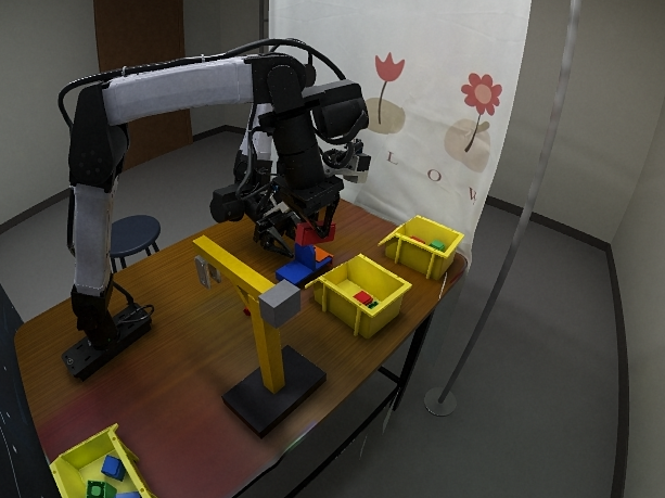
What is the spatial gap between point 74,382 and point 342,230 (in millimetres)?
737

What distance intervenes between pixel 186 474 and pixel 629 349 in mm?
2046

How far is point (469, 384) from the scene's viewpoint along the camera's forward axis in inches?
53.25

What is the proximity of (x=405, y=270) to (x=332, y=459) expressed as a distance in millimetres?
622

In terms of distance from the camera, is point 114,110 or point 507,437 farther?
point 507,437

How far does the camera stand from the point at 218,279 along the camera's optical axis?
1.594 feet

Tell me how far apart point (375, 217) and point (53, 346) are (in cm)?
89.2

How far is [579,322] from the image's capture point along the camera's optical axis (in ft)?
5.385

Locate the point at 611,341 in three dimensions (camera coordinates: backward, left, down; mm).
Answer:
(-1511, -1628, 533)

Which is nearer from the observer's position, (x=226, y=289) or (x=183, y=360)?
(x=183, y=360)

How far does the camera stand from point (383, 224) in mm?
969

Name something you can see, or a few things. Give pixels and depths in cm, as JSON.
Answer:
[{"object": "yellow bin", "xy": [419, 228], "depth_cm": 86.3}, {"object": "blue block", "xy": [110, 468], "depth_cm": 35.4}, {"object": "long red block", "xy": [305, 233], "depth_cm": 52.5}, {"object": "yellow stand", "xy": [272, 381], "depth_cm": 47.8}]

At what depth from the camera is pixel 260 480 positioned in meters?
0.998

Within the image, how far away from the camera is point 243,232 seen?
90.3cm

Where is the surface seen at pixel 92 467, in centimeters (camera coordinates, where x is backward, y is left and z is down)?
(-36.3, 36.5, 33.2)

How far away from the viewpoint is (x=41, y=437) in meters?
0.378

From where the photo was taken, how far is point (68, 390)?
0.467 meters

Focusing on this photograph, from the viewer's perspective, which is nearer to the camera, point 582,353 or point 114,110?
point 114,110
